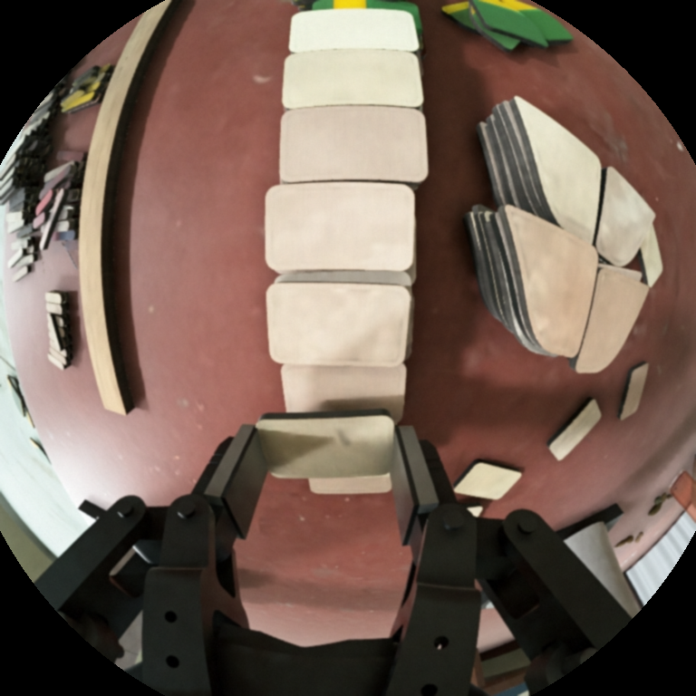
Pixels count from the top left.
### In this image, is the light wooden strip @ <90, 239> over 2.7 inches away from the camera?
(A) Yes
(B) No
A

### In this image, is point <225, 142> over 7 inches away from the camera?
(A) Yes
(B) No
B

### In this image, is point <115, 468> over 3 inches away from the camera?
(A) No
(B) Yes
B

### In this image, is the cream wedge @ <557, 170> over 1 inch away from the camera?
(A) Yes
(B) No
A

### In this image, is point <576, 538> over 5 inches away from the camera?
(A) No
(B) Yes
B

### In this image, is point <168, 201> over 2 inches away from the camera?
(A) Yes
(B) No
A

